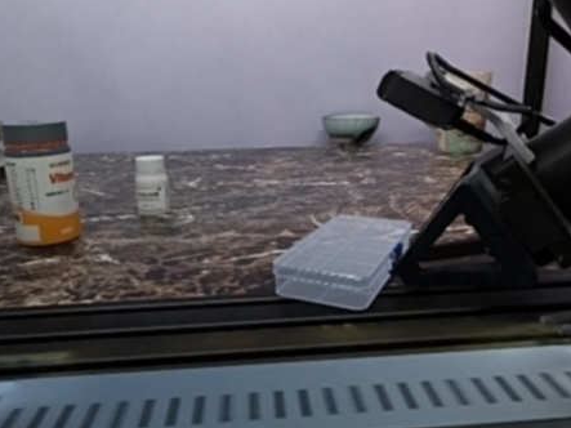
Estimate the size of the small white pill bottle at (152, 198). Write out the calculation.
Actual span: about 4.5 cm
Opposite edges: (150, 171), (154, 215)
Apparent span = sqrt((154 - 150)^2 + (215 - 171)^2) = 44 px
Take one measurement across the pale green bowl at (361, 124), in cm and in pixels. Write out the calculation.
Actual span: about 9.9 cm
Opposite edges: (325, 131), (376, 131)
Apparent span = 376 - 325 = 51 px
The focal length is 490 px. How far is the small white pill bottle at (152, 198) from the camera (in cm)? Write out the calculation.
Distance = focal length * actual span / apparent span = 490 * 4.5 / 44 = 50.1 cm
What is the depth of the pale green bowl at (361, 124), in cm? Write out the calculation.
Distance = focal length * actual span / apparent span = 490 * 9.9 / 51 = 95.1 cm
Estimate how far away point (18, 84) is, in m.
0.981
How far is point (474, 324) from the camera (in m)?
0.275
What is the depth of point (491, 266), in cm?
28.2
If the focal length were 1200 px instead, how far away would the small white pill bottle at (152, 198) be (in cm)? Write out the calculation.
Distance = focal length * actual span / apparent span = 1200 * 4.5 / 44 = 122.7 cm
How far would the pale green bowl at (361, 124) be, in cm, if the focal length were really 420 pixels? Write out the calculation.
Distance = focal length * actual span / apparent span = 420 * 9.9 / 51 = 81.5 cm
